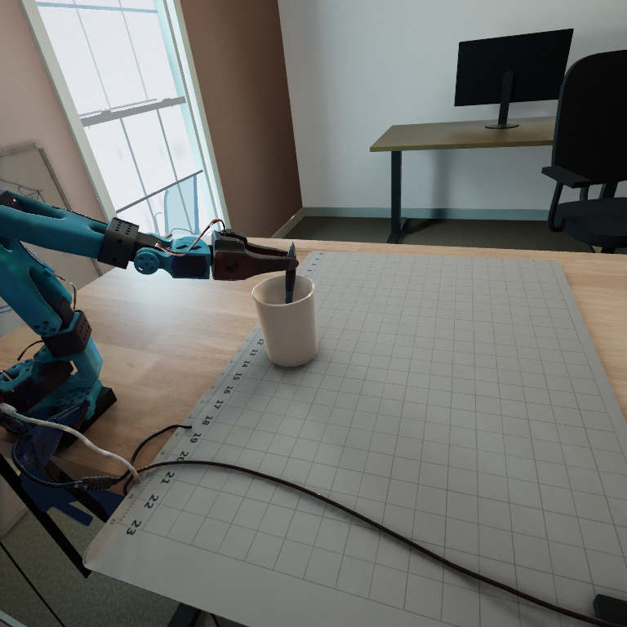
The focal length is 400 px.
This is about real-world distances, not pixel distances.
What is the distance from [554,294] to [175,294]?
0.63 metres

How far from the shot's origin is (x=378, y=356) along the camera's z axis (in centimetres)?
52.8

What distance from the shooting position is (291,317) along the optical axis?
48.0 cm

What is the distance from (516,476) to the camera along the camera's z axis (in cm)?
36.5

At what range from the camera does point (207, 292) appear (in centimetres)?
73.2

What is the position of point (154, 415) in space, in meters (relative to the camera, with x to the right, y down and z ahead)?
(-0.189, 0.122, 0.479)

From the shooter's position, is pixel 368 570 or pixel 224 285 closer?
pixel 368 570

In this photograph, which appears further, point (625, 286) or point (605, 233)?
point (605, 233)

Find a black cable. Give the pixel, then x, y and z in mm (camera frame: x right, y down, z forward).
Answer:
(20, 466), at (-261, 137, 359)

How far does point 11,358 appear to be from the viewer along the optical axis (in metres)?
0.61

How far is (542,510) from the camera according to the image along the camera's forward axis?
1.104ft

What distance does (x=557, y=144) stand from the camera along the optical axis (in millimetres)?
1890

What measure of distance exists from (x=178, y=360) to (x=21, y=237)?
0.833ft

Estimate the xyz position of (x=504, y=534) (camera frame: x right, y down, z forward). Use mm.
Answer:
(154, 178, 323)

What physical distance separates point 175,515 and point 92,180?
5.231 feet

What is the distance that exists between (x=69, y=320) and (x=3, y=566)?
1.33 metres

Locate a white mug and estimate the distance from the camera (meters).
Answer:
(286, 326), 0.486 meters

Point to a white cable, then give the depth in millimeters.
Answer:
(131, 468), 389 millimeters

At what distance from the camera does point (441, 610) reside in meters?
0.28

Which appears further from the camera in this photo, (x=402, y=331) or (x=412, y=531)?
(x=402, y=331)
